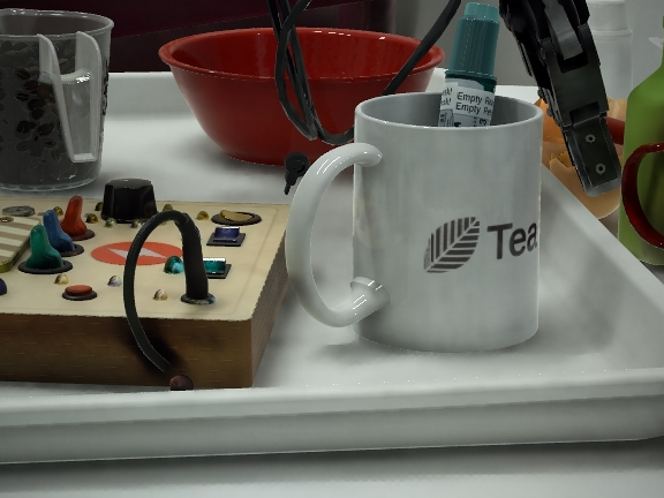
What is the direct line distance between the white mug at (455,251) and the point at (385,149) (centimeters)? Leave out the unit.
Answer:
5.2
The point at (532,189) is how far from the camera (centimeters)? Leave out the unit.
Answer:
104.5
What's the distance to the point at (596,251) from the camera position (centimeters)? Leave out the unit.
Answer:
111.3
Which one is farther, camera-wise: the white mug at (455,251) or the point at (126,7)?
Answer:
point at (126,7)
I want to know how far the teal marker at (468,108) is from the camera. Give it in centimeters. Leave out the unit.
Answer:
106.9
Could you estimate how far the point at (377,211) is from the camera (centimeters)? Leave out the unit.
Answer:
104.0
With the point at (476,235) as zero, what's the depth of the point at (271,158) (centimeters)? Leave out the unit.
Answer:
35.0
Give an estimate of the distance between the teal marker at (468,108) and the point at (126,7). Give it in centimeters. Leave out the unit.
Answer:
126.8
